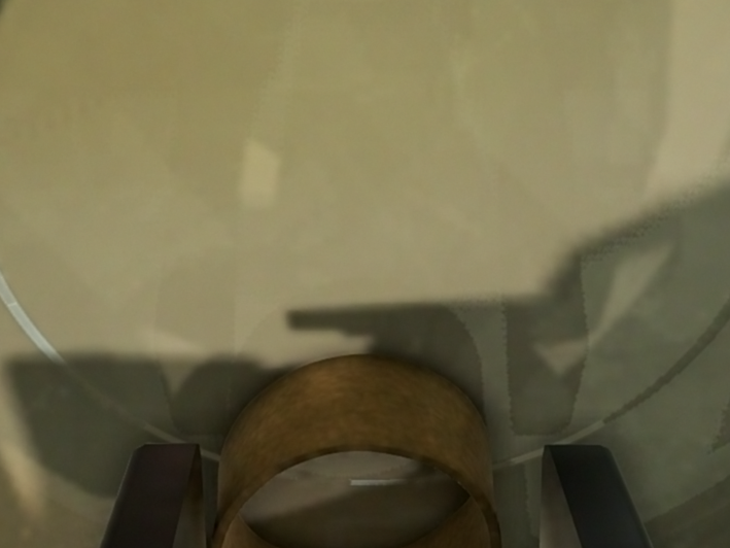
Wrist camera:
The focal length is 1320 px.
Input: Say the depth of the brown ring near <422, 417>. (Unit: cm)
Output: Close to 12.4 cm.
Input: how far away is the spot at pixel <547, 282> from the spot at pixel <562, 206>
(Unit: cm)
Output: Best guess: 0.9 cm.
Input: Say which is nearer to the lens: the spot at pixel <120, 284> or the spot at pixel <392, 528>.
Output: The spot at pixel <120, 284> is closer to the camera.
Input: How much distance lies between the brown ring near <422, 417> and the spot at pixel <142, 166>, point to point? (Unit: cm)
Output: Somewhere around 3.5 cm.
